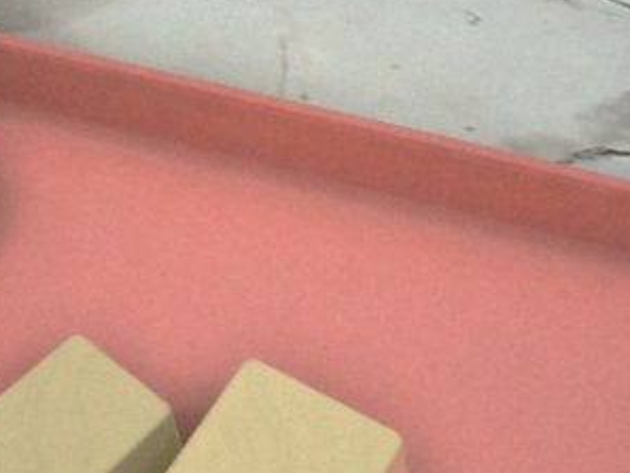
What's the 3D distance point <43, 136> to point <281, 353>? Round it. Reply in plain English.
They're about 6 centimeters apart.
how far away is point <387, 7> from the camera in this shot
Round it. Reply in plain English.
Its depth is about 21 centimeters.
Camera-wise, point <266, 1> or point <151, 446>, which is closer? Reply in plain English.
That's point <151, 446>.
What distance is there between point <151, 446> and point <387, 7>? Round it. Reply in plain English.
I'd say 12 centimeters.
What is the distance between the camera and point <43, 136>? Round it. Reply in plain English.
It's roughly 18 centimeters from the lens.
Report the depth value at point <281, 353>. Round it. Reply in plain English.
Its depth is about 15 centimeters.
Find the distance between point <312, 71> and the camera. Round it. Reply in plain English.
The camera is 20 centimeters from point <312, 71>.
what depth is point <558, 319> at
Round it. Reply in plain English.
I'd say 16 centimeters.
